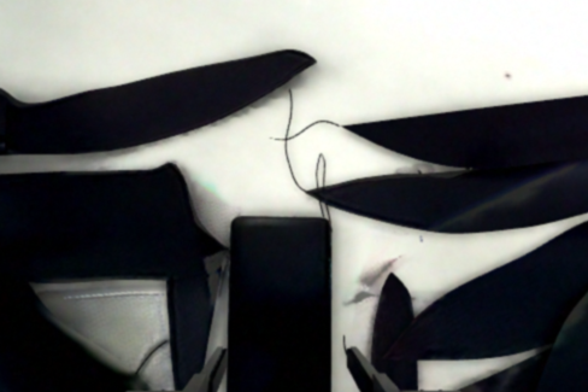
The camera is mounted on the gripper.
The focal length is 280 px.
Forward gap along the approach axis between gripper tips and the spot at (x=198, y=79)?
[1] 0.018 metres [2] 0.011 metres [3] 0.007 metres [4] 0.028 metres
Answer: [4] 0.028 metres
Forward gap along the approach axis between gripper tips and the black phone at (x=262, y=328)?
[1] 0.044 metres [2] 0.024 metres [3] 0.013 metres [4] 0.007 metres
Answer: [2] 0.024 metres
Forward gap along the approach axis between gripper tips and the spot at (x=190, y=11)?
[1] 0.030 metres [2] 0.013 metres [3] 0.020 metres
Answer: [1] 0.030 metres
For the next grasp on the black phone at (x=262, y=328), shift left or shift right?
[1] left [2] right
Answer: [1] left
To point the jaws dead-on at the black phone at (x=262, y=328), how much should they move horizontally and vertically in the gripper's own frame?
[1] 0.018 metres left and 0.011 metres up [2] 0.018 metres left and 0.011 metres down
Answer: [1] 0.018 metres left and 0.011 metres up
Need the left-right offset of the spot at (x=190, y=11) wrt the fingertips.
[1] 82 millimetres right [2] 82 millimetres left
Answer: [2] 82 millimetres left
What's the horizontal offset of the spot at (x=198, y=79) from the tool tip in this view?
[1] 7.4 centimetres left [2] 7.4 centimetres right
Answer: [1] 7.4 centimetres left
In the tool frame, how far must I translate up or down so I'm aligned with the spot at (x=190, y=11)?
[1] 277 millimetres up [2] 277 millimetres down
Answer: [1] 277 millimetres up
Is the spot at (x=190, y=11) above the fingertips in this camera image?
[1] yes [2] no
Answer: [1] yes
